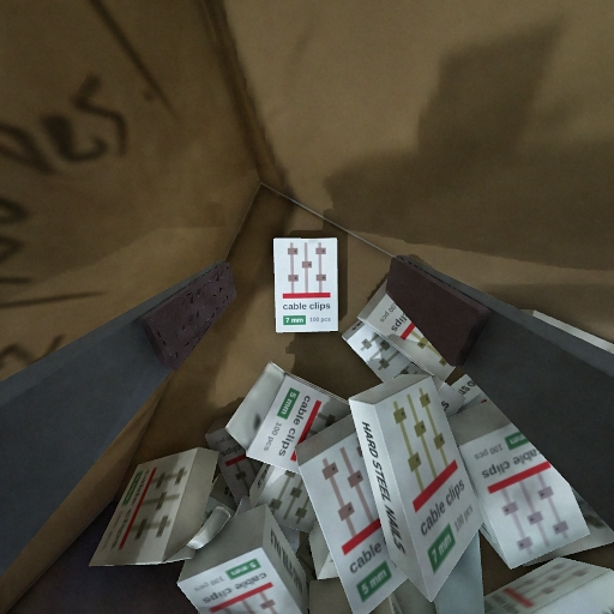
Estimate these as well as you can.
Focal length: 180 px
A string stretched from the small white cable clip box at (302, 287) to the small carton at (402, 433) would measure thirteen centimetres.
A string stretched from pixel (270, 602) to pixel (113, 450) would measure eighteen centimetres.
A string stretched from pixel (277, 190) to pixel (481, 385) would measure twenty-two centimetres.
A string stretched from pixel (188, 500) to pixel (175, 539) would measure two centimetres.
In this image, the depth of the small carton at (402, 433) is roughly eleven centimetres.
